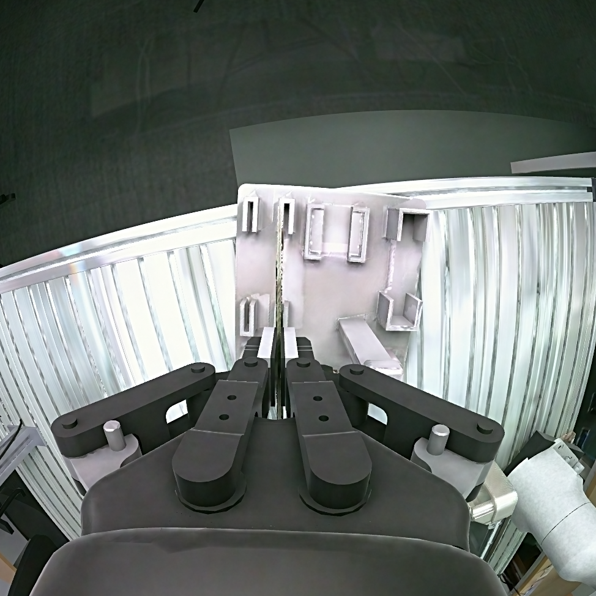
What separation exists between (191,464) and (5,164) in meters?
1.812

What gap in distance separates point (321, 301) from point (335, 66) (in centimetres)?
109.1

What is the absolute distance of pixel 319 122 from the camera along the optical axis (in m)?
1.058

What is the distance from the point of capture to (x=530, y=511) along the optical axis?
13.90 inches

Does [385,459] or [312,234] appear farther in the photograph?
[312,234]

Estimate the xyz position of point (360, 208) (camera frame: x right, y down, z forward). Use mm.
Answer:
(65, -93, 322)

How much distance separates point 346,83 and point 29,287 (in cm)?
117.8

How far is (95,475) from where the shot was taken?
0.061 metres

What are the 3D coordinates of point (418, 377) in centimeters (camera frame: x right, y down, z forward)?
(16.6, 11.0, 41.5)

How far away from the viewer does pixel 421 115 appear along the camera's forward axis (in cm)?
105.5

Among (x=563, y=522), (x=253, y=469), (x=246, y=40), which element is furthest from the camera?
(x=246, y=40)

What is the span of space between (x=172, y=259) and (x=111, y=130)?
1084 millimetres

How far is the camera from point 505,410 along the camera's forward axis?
0.441 m

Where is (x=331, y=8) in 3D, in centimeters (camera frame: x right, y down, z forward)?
(13.8, -115.6, 92.1)

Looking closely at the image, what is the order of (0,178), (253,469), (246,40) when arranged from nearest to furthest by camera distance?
(253,469)
(246,40)
(0,178)

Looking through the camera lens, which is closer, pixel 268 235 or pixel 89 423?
pixel 89 423

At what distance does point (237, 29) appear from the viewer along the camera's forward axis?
0.937 meters

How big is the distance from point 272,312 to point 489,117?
4.383 ft

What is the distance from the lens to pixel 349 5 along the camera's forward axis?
917 millimetres

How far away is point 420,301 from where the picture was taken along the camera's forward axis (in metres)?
0.324

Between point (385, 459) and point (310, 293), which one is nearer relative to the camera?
point (385, 459)

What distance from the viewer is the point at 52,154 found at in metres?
1.022

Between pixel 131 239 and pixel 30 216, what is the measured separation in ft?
4.216
